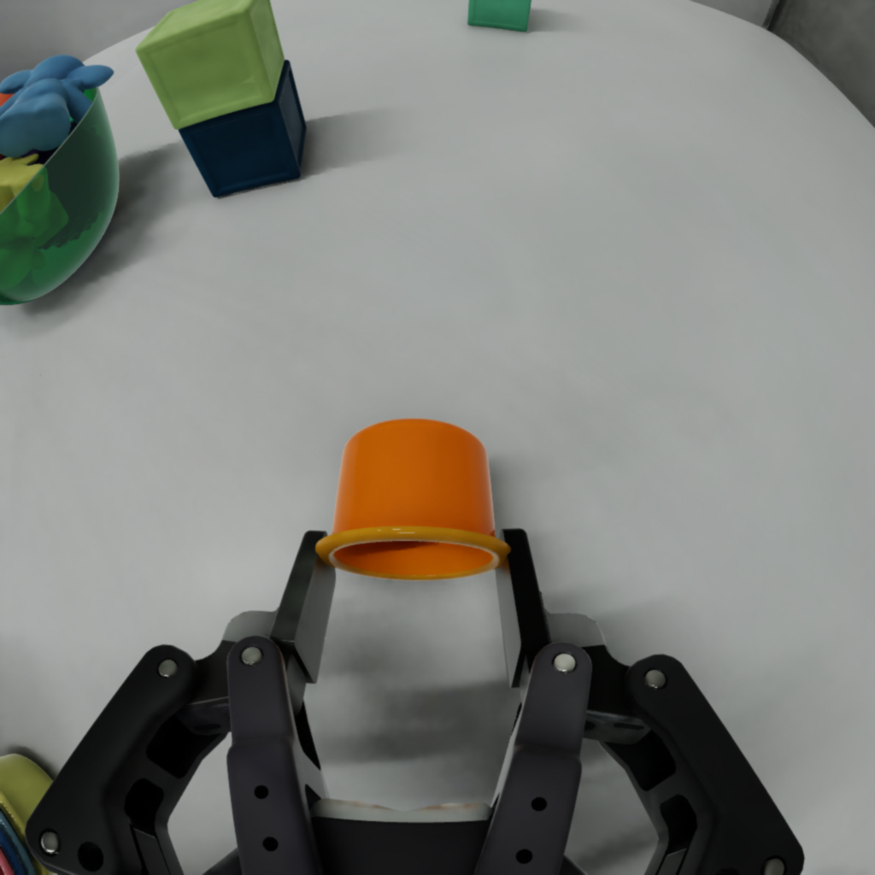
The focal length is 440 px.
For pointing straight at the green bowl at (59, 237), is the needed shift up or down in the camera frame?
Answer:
up
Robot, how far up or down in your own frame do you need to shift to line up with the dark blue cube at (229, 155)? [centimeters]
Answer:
up 12.6 cm
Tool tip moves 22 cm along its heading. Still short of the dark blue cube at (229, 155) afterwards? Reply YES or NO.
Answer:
NO
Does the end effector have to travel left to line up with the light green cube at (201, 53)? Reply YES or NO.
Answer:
YES
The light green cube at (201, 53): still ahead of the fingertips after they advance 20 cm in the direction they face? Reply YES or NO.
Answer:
NO
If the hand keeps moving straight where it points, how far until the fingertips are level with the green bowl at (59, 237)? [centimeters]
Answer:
9.4 cm
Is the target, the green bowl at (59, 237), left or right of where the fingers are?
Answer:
left
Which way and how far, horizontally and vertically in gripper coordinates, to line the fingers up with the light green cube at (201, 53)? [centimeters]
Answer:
left 9.6 cm, then up 17.2 cm
